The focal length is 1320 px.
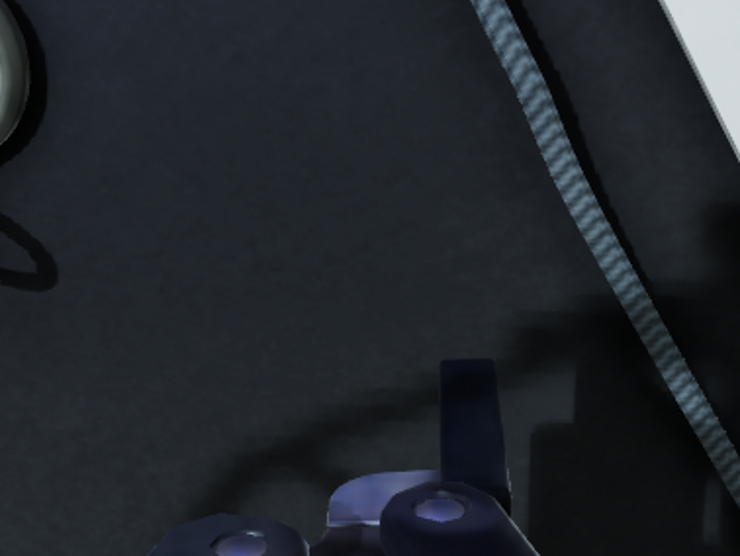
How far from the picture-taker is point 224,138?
22.2 cm

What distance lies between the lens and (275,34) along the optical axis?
0.707 feet

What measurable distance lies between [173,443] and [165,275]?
3.2 centimetres

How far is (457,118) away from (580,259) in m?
0.03

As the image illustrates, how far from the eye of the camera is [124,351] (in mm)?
235

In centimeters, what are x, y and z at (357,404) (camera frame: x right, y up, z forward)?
(-0.2, -2.3, 23.6)

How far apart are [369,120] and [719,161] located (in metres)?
0.06

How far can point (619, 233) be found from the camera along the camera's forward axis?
0.22 meters

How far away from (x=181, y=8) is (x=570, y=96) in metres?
0.06

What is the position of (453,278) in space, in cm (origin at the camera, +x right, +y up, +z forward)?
(1.4, 0.0, 22.7)

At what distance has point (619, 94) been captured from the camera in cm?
21.5

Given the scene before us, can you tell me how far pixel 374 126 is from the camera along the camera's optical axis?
21.9cm

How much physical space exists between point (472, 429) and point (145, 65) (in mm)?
101

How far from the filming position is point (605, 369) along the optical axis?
23.1 cm

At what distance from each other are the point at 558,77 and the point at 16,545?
5.21 inches

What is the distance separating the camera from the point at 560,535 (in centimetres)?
24.3

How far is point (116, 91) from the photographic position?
0.22 metres

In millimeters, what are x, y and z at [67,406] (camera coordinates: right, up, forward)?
(-54, -23, 239)
